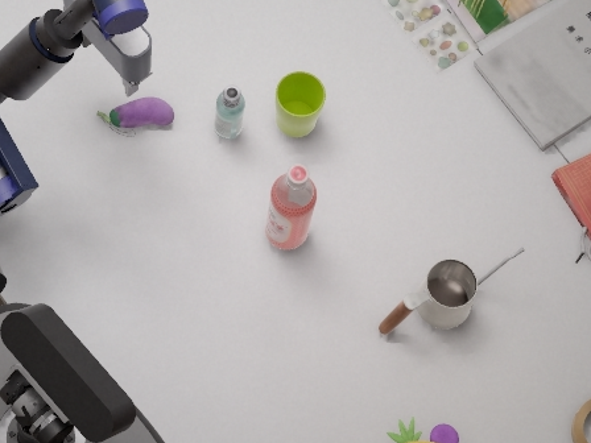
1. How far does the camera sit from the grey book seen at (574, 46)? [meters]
2.83 m.
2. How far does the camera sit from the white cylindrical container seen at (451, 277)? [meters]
2.70 m.
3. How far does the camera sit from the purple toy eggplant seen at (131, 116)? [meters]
2.72 m.
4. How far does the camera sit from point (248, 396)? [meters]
2.62 m.
